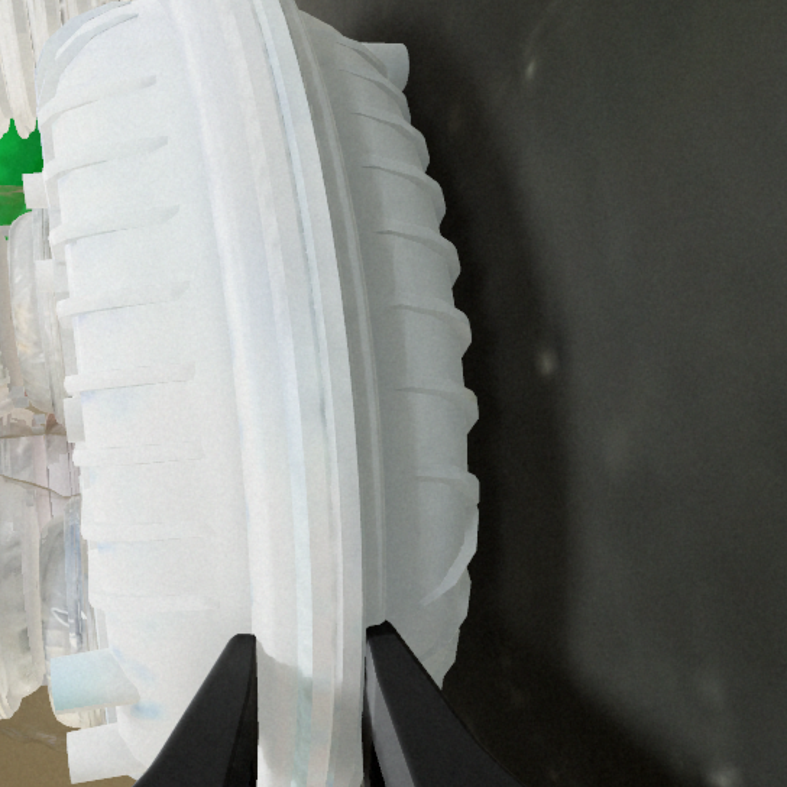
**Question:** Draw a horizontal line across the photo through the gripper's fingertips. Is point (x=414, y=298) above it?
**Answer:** yes

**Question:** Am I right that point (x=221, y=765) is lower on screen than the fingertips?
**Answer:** yes

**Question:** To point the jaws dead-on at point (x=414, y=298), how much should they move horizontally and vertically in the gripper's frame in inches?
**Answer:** right by 0.5 and up by 1.7

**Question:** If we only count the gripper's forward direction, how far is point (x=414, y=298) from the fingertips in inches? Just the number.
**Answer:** 0.8

